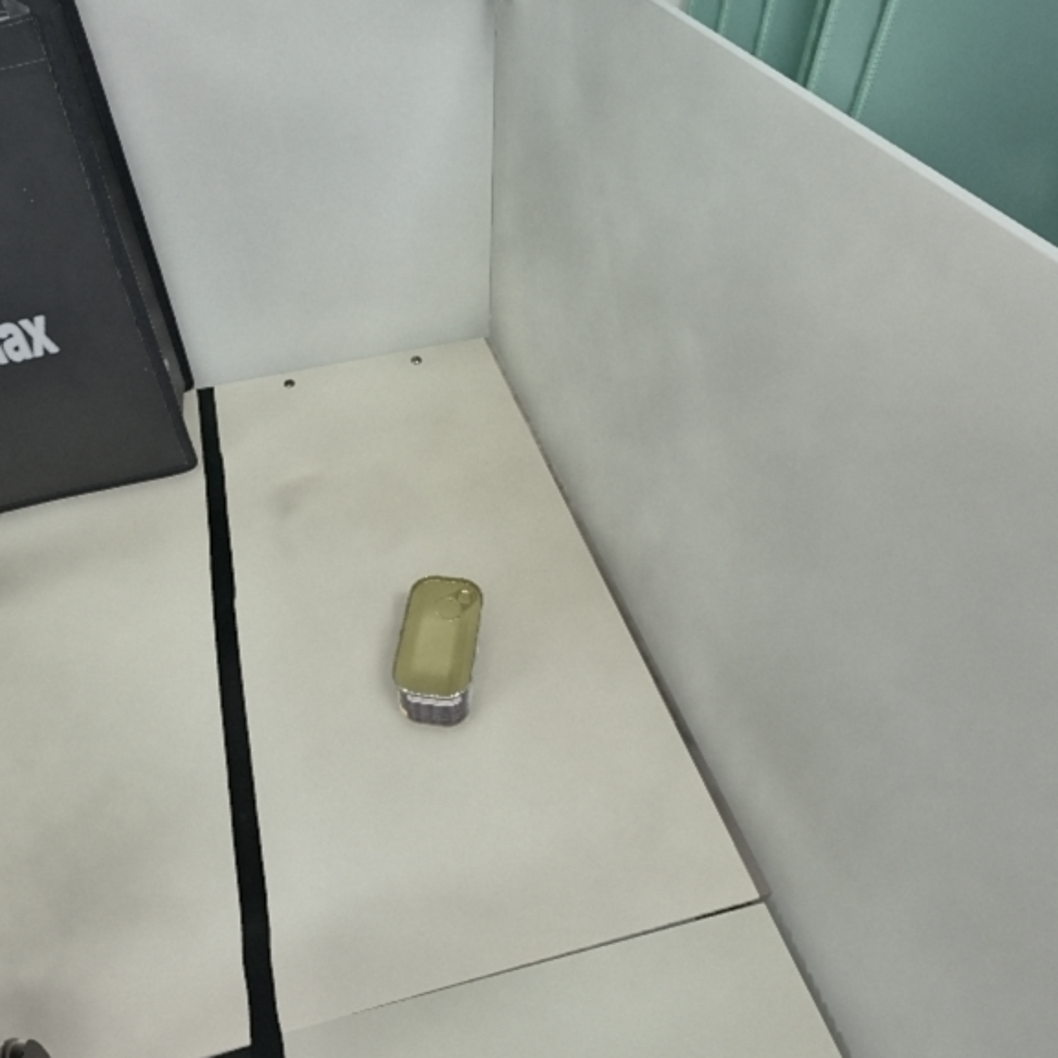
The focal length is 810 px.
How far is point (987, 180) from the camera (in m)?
0.85
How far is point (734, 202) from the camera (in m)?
0.39
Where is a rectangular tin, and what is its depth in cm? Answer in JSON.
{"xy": [424, 655], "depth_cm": 56.7}
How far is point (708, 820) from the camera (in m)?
0.53
